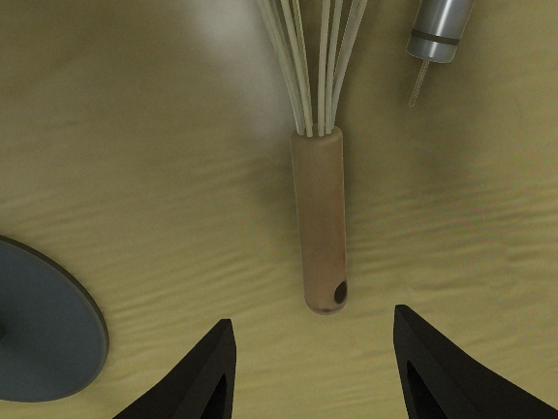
1. the surface at (72,306) vs the wooden handled whisk @ (312,199), which is further away
The surface at (72,306).
2. What's the range from the camera to the large steel whisk @ (444,24)? Roughly is fine.
Approximately 14 cm.
3. the depth at the surface at (68,375)? Roughly is fine.
Approximately 26 cm.
4. Is the camera closer to the surface at (459,27) than to the surface at (339,209)? Answer yes or no.
Yes.
5. Now find how far the wooden handled whisk @ (312,199) is from the large steel whisk @ (444,24). Roughly is fine.
Approximately 8 cm.
